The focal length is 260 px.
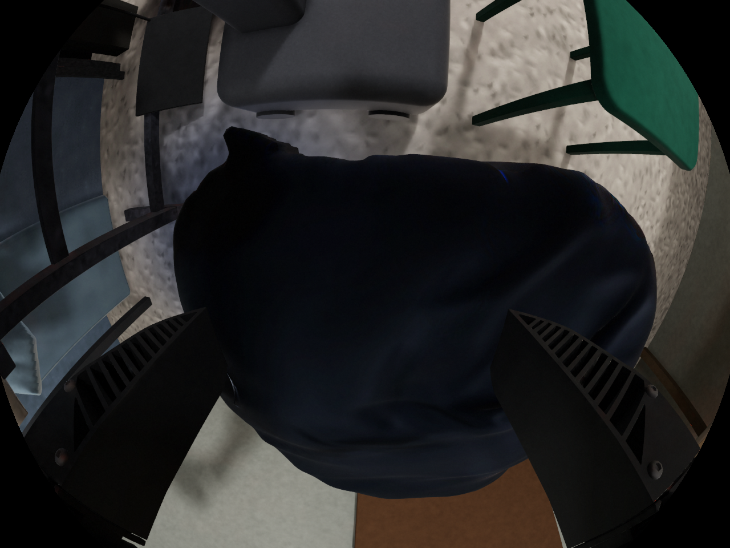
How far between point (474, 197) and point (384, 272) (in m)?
0.058

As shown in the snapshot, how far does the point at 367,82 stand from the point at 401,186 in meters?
0.371

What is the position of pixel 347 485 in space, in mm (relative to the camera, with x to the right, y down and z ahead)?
(-27, 313, 297)

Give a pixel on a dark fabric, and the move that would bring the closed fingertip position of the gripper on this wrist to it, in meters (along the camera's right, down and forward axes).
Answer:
(238, 142), offset (-0.096, -0.117, 0.083)

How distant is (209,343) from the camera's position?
0.064m

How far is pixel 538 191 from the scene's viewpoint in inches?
4.59

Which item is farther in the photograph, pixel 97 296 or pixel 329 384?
pixel 97 296

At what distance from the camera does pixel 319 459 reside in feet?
0.773

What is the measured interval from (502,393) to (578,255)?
11.0cm

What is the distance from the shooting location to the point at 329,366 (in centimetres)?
12.9

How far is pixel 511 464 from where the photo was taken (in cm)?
20.8

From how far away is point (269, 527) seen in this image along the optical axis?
60.1 cm

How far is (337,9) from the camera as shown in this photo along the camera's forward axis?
0.287 m

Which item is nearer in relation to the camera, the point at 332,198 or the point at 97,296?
the point at 332,198

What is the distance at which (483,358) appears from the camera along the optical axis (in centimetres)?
13.6

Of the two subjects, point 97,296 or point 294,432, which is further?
point 97,296

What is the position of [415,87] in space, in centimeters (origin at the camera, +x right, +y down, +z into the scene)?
(8.6, -31.9, 36.1)
